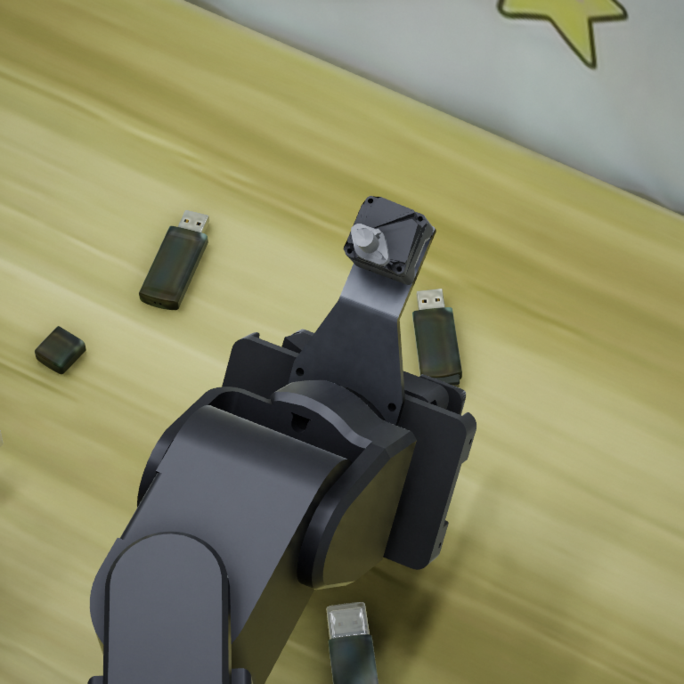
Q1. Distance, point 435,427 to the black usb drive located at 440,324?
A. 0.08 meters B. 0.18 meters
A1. B

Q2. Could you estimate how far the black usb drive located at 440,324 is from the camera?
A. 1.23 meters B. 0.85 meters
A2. A

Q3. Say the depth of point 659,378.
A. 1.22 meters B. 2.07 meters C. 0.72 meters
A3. A

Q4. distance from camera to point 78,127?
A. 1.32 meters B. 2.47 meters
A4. A

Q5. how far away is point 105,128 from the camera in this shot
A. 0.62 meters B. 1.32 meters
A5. B

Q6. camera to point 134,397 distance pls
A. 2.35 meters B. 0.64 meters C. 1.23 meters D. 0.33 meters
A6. C

